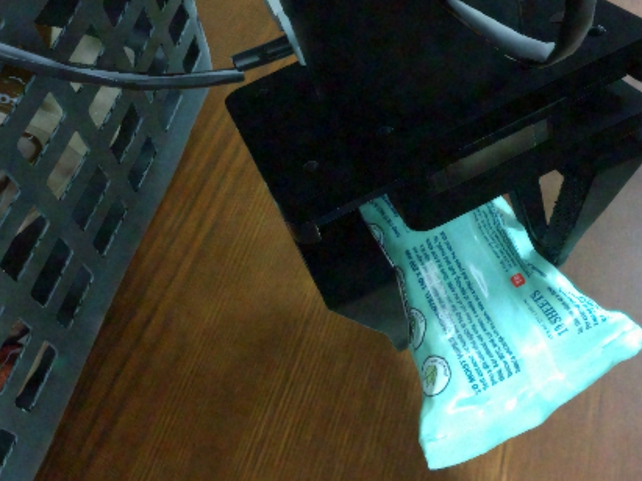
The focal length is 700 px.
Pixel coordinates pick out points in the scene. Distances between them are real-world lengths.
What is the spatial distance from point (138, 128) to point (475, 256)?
0.17m

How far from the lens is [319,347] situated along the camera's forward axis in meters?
0.33

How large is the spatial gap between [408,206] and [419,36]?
43 millimetres

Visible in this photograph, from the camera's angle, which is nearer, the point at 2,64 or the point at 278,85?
the point at 278,85

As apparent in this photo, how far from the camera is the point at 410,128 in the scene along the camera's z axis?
166mm

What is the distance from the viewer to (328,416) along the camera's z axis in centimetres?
30.9

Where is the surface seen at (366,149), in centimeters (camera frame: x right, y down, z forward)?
(1.1, -2.2, 16.6)

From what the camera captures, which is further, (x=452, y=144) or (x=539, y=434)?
(x=539, y=434)

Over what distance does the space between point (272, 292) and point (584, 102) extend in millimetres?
199

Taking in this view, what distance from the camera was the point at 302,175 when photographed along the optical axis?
16.6 cm

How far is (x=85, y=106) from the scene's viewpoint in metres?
0.29

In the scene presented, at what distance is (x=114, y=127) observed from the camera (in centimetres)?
31.0

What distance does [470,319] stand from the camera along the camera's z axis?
0.23 m

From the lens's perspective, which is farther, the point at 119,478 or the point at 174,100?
the point at 174,100

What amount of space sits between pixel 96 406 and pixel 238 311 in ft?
0.26

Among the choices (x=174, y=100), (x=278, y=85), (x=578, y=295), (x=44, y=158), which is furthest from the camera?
(x=174, y=100)

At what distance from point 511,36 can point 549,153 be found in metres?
0.05

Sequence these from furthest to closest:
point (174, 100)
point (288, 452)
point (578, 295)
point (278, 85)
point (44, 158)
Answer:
point (174, 100) > point (288, 452) > point (44, 158) > point (578, 295) > point (278, 85)

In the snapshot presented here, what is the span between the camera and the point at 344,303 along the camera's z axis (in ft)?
0.59

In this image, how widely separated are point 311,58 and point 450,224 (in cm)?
9.6

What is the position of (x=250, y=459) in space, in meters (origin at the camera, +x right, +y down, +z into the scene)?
(-0.030, 0.094, 0.307)

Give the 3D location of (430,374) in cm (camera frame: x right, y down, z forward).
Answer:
(3.5, 4.2, 22.2)

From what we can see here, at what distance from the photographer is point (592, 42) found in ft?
0.55
